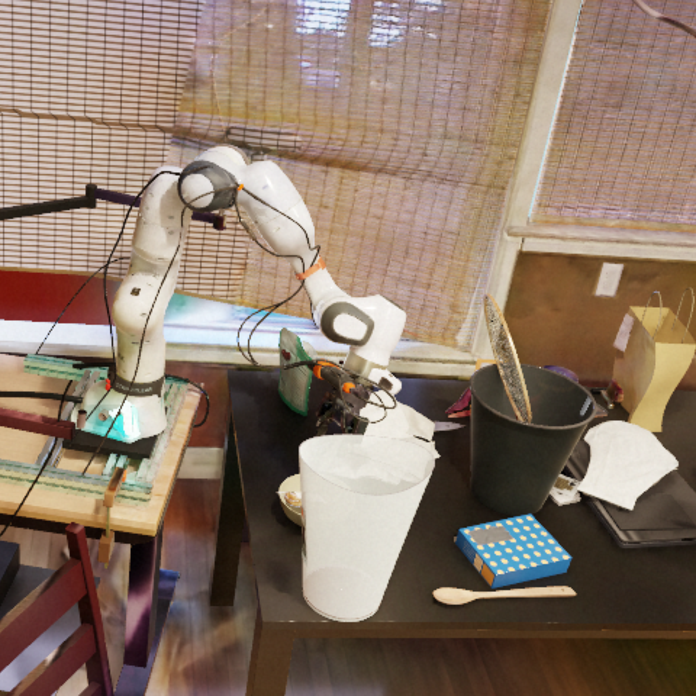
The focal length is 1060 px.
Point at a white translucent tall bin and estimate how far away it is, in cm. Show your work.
Location: (360, 499)
Edges: (366, 435), (366, 617)
Apparent size = 617 - 435 = 182 px
Real size: about 34.9 cm
Depth = focal length * real size / apparent size = 1060 * 34.9 / 182 = 203.3 cm
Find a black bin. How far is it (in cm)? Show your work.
Location: (505, 470)
Edges: (471, 440), (578, 440)
Apparent size = 578 - 471 = 107 px
Real size: about 23.1 cm
Depth = focal length * real size / apparent size = 1060 * 23.1 / 107 = 228.8 cm
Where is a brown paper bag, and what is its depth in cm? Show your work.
Location: (640, 369)
Edges: (616, 338), (688, 367)
Apparent size = sqrt((688 - 616)^2 + (367 - 338)^2) = 78 px
Real size: about 21.2 cm
Depth = focal length * real size / apparent size = 1060 * 21.2 / 78 = 288.1 cm
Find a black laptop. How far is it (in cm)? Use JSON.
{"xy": [692, 503], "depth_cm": 247.7}
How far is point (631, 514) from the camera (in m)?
2.40
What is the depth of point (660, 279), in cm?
350.4
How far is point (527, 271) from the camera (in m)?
3.43
